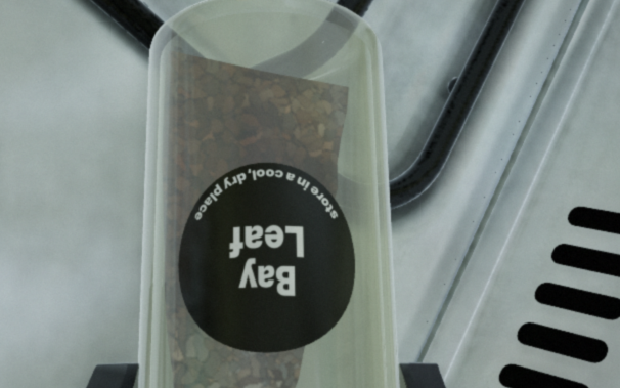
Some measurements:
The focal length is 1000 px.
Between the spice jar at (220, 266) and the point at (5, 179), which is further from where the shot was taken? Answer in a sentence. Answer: It's the point at (5, 179).
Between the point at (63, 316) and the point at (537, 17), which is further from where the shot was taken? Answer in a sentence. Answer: It's the point at (537, 17).
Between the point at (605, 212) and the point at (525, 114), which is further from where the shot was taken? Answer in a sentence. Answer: It's the point at (525, 114).
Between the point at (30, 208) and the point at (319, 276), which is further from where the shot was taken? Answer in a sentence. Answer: It's the point at (30, 208).
